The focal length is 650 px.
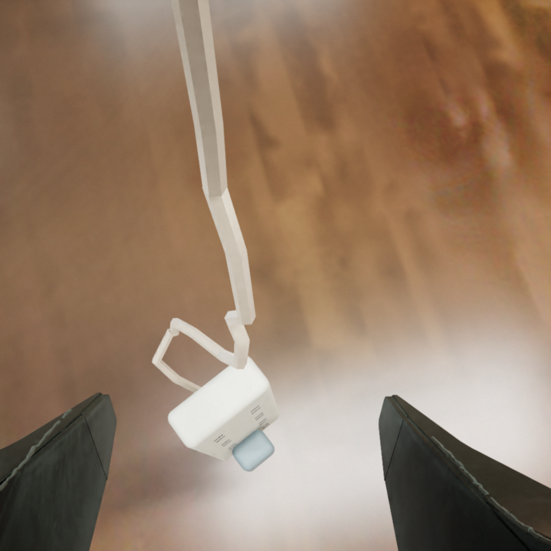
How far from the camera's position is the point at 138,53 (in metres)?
0.913

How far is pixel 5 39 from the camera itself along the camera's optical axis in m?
0.912

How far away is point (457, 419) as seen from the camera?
0.745 meters

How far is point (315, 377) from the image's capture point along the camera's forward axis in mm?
755

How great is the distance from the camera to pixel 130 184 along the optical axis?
32.95 inches

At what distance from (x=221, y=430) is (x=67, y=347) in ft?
1.200

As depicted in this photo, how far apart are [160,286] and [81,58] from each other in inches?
14.21

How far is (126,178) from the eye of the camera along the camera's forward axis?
2.755 feet

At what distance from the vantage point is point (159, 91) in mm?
891

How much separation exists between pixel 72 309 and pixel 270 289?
0.238m

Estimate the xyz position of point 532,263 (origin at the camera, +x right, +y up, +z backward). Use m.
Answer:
(0.325, 0.015, -0.821)

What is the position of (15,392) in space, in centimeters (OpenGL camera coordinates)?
(-29.3, -13.2, -73.4)

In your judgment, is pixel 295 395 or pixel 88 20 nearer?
pixel 295 395

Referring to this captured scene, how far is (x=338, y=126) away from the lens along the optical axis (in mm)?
883

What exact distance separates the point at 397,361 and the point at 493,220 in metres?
0.232

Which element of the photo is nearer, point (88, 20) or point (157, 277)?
point (157, 277)

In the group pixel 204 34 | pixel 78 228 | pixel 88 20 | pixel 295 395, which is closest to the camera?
pixel 204 34
